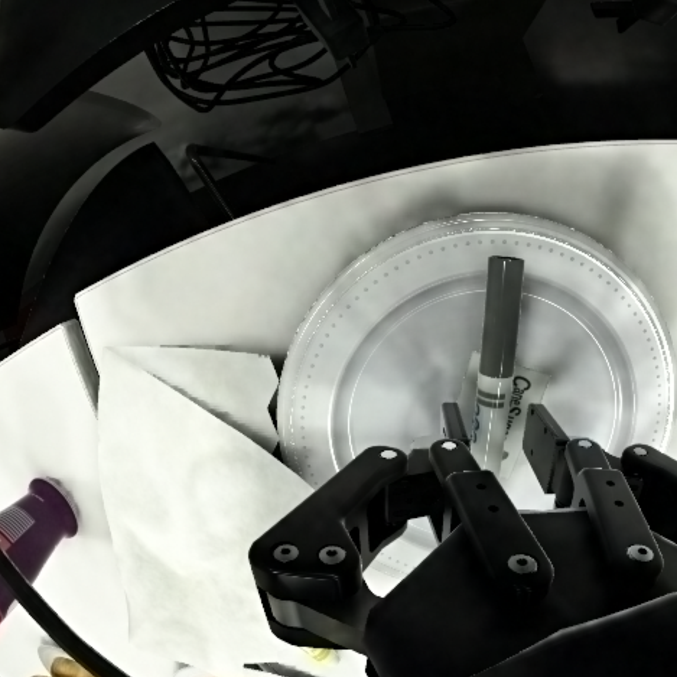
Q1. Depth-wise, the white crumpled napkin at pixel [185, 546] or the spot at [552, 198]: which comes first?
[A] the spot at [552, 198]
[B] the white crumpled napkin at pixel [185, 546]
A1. [A]

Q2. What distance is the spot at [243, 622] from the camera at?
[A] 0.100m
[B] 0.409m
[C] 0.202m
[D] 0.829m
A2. [C]

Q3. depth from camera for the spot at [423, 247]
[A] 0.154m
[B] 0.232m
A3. [A]

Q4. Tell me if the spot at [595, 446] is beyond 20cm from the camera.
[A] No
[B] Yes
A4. [A]

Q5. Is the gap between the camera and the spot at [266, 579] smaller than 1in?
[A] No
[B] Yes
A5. [A]

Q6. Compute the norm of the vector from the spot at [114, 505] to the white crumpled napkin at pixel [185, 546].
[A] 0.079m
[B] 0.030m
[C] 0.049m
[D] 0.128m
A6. [C]

